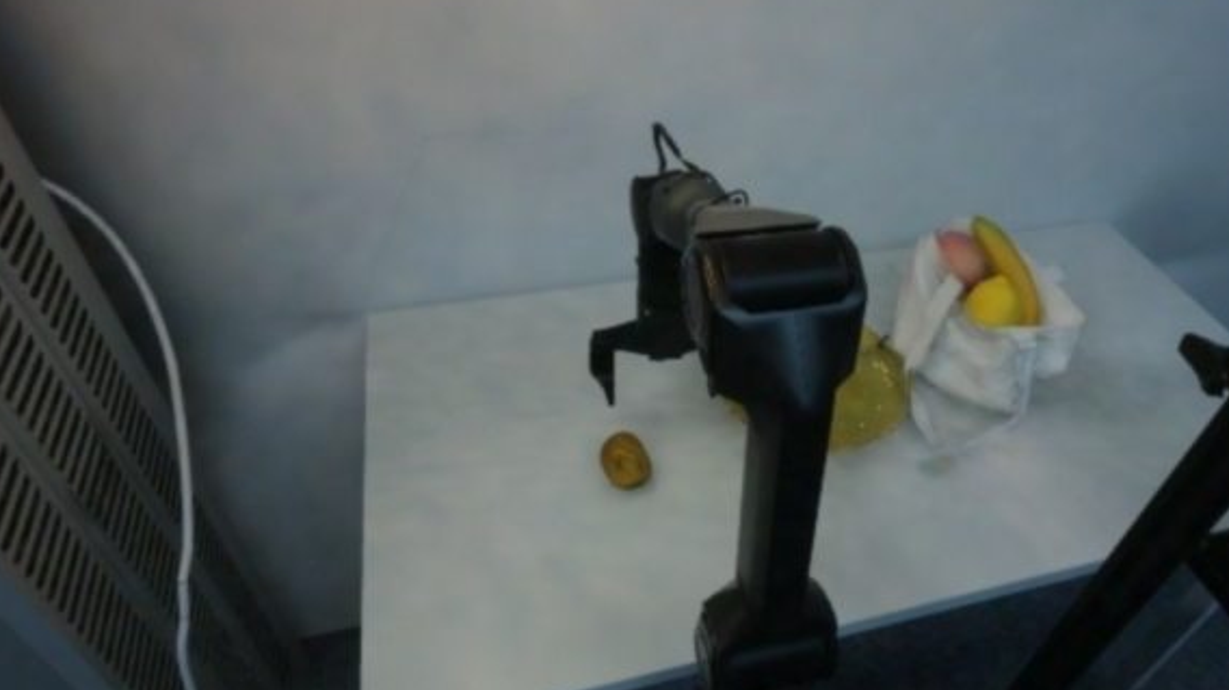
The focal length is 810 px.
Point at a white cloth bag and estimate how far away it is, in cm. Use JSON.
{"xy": [989, 355], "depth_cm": 95.8}
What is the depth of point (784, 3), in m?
0.957
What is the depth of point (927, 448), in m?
0.982
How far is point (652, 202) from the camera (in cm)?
65.4
